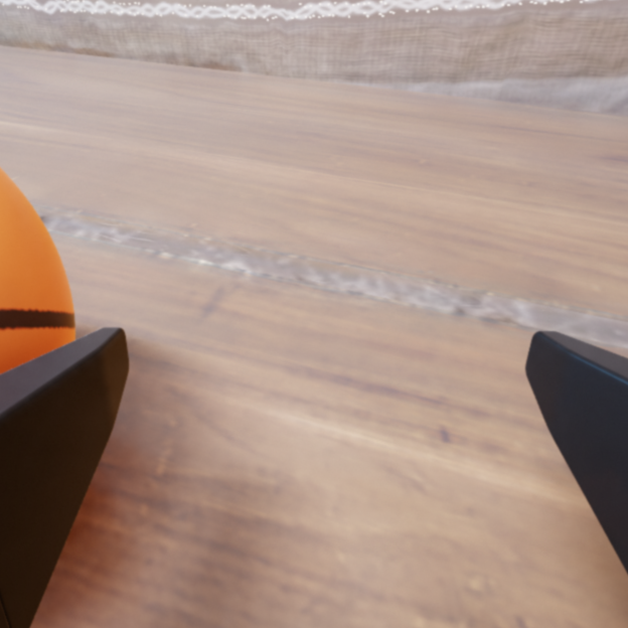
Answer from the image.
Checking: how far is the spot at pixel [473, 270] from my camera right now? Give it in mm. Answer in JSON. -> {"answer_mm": 236}
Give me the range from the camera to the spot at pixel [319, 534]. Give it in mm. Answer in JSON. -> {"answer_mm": 140}
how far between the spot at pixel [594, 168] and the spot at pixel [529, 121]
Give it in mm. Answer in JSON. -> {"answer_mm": 79}
